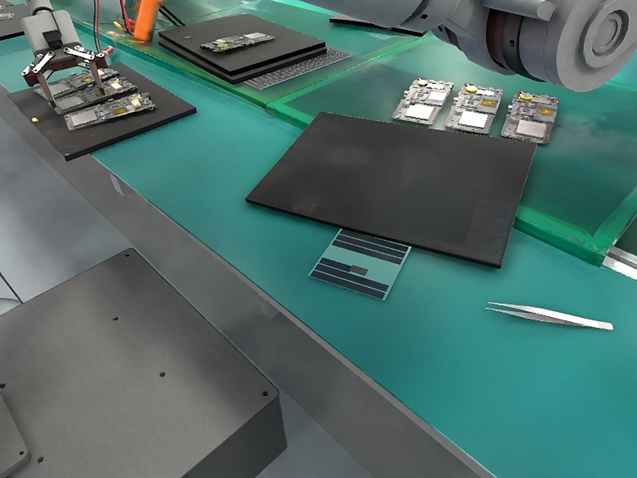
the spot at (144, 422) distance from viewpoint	78.7 cm.
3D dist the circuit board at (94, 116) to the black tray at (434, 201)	63.1 cm.
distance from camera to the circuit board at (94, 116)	85.4 cm.
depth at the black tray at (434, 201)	61.8 cm.
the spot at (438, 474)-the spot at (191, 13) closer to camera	The spot at (438, 474).
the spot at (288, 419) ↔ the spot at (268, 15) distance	108.1 cm.
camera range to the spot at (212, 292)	153.7 cm.
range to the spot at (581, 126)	75.5 cm.
